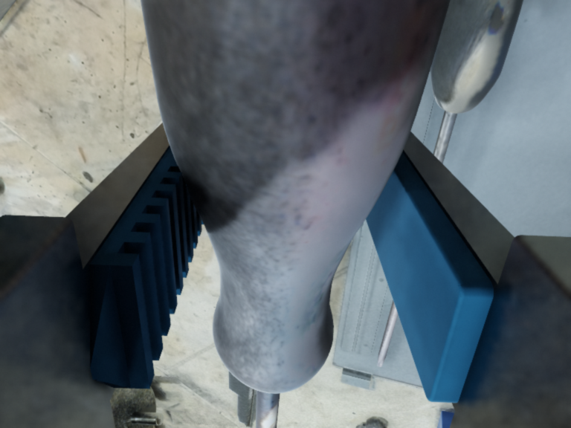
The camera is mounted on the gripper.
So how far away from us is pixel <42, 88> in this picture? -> 21.4 cm
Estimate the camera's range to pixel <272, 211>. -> 5.5 cm
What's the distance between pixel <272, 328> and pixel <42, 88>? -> 19.3 cm
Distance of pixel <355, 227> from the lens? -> 6.4 cm
